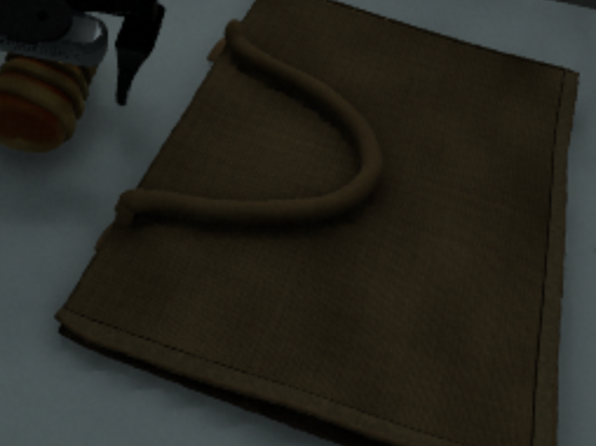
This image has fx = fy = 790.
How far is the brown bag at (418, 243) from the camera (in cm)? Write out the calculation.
True size ~ 28.3 cm
Opposite edges: (160, 148), (562, 297)
Size in pixels = sqrt((562 - 160)**2 + (297 - 148)**2) = 429 px
Depth = focal length * true size / size in pixels = 790 * 28.3 / 429 = 52.1 cm
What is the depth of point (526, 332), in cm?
47.8
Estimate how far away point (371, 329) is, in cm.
46.6
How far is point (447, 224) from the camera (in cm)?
53.3
